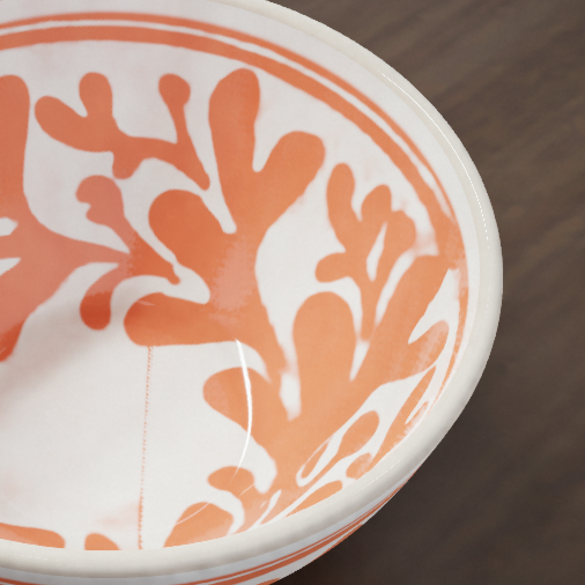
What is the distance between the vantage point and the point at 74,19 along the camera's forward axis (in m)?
0.245

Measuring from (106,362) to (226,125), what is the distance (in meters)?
0.047

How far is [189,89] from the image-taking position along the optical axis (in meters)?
0.254

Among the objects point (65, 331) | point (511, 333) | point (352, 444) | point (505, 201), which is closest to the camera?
point (352, 444)

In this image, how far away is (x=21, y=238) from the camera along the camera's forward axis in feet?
0.847

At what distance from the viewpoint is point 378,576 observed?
0.246 meters

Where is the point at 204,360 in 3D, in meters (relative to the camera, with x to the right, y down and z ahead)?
(-0.016, 0.012, 0.258)

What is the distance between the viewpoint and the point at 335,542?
195 mm

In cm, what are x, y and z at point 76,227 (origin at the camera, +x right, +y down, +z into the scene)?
(-3.9, -1.2, 26.2)

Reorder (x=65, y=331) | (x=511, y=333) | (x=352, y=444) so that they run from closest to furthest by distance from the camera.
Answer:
(x=352, y=444)
(x=65, y=331)
(x=511, y=333)

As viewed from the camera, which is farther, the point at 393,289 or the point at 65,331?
the point at 65,331

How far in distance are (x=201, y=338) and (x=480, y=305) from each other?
0.070 m

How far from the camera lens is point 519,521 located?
0.256m

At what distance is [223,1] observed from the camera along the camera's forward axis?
243 millimetres

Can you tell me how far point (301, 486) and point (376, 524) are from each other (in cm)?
2.6

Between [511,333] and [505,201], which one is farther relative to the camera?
[505,201]

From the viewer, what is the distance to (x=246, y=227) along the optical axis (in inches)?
10.21

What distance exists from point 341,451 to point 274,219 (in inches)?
1.86

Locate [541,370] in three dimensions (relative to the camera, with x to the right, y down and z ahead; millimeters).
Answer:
(47, 15, 278)

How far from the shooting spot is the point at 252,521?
23.1 centimetres

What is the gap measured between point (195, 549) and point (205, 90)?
102mm

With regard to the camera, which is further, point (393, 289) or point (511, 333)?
point (511, 333)

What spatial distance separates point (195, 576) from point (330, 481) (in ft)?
0.171
